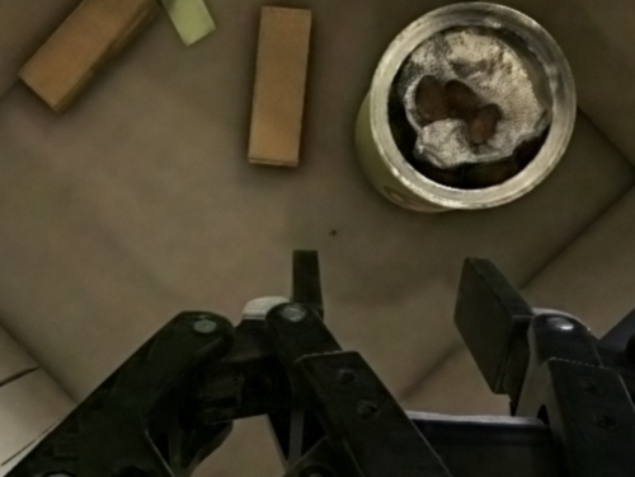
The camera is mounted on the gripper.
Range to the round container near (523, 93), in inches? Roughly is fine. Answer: 11
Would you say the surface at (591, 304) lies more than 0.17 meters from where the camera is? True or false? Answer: True.
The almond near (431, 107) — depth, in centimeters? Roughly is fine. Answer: 26
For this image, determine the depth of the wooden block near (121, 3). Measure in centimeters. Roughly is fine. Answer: 29
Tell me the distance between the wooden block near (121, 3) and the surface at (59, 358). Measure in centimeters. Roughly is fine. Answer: 19
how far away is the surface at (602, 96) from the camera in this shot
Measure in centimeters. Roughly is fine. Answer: 30
